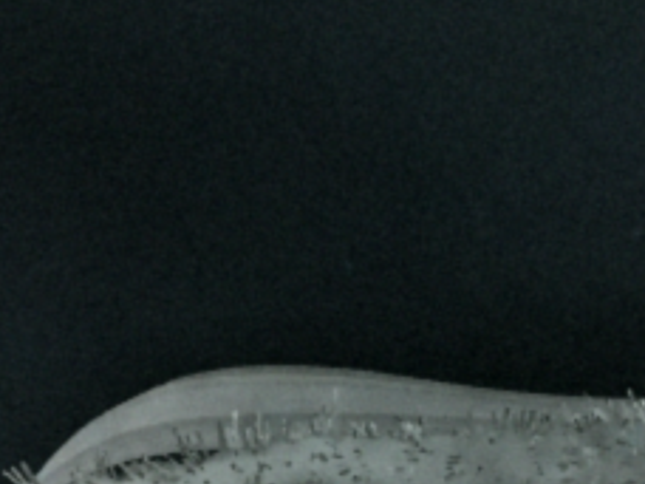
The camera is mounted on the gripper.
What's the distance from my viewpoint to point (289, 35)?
137mm.
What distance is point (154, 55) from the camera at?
138mm.
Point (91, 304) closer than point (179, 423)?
No.
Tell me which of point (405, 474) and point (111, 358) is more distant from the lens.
Point (111, 358).
